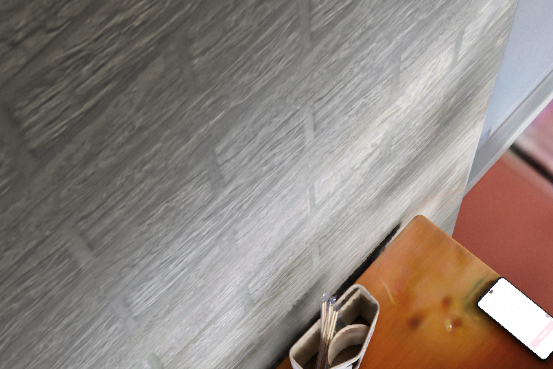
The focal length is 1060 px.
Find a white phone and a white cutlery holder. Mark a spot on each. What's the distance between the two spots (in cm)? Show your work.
White phone: pixel (497, 303), depth ≈ 189.3 cm
White cutlery holder: pixel (350, 347), depth ≈ 188.5 cm
Difference in the image plane ≈ 27.2 cm
Depth difference = 189.3 - 188.5 = 0.8 cm
Total distance = √(difference in the image plane² + depth difference²) = √(27.2² + 0.8²) = 27.2 cm
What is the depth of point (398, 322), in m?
1.91
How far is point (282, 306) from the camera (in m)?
1.72
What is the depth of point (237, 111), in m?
1.06
